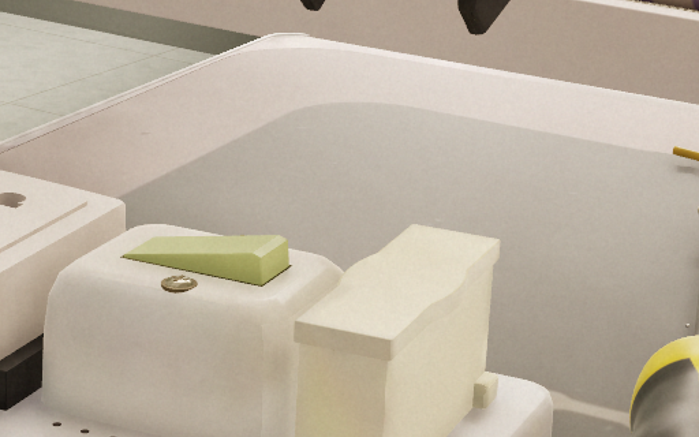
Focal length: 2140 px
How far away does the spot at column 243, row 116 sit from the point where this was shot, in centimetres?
72.4
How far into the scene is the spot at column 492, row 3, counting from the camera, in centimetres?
47.4
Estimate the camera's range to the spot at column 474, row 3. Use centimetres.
46.6
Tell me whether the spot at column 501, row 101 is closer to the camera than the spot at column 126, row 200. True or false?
false
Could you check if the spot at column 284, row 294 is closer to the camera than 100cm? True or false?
true
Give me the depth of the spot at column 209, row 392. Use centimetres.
43.3
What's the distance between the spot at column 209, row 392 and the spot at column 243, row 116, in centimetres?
29.9
